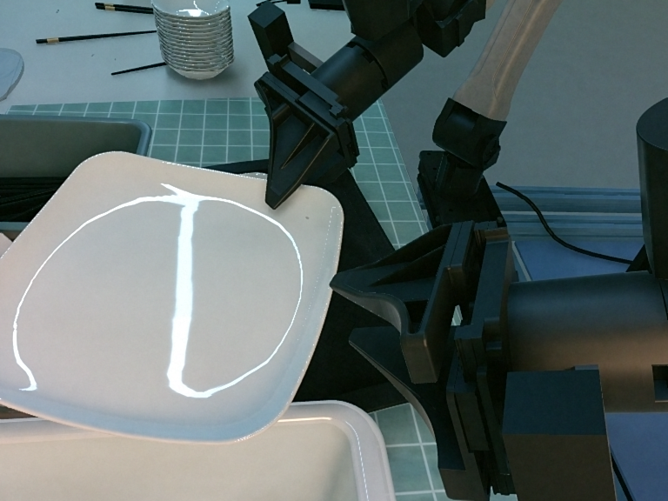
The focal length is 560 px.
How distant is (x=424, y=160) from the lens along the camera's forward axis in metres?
0.885

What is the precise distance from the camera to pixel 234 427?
0.326 m

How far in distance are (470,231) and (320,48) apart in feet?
3.356

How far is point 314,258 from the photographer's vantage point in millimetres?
432

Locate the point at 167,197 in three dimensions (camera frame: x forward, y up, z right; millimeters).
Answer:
(476, 45, -143)

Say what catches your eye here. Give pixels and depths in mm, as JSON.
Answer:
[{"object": "white square plate", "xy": [123, 321], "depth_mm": 388}]

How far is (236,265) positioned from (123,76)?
0.750 metres

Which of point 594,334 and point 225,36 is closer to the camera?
point 594,334

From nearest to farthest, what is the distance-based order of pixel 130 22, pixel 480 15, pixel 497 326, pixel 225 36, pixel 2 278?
pixel 497 326 < pixel 2 278 < pixel 480 15 < pixel 225 36 < pixel 130 22

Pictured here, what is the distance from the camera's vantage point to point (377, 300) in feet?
0.848

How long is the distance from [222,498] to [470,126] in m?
0.527

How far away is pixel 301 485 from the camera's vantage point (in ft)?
1.480

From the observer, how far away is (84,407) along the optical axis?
34.0 cm

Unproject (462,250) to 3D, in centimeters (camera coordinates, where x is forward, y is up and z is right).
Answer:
(25.0, 0.0, 5.8)

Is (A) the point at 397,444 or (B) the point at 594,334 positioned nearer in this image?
(B) the point at 594,334

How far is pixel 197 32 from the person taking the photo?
96.1cm

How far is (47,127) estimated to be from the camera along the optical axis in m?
0.746

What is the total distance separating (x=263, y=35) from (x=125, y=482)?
1.291 feet
